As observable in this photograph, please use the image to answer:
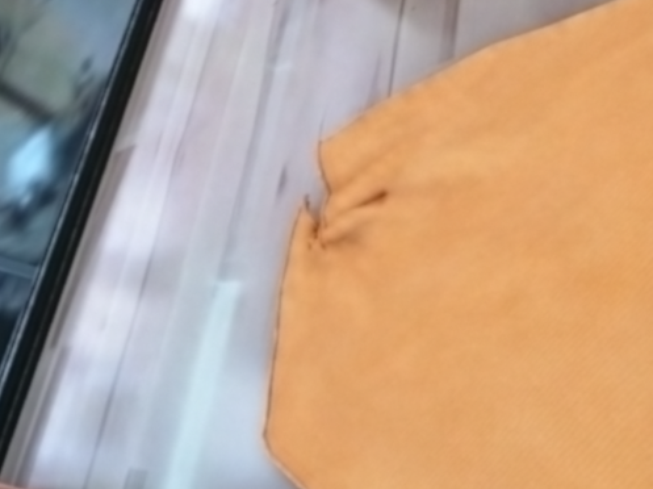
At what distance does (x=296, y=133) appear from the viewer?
0.425m

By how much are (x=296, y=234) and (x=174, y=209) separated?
179 mm

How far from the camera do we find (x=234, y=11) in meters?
0.560

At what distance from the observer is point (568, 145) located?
0.251 meters

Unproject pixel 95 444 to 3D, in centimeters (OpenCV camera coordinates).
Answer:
(-14.2, 12.3, 47.8)

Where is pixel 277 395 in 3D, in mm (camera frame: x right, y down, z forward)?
(-21, 69, 342)

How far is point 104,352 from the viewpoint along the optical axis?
1.689 ft

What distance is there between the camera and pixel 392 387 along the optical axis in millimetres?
286

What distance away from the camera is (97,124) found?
0.643 meters

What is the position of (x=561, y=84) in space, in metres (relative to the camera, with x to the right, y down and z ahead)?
(0.093, -0.063, 0.257)

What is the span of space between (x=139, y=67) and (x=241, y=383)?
401mm

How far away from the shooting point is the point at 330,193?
0.348 m

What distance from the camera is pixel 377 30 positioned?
1.297 feet

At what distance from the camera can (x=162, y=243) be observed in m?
0.508
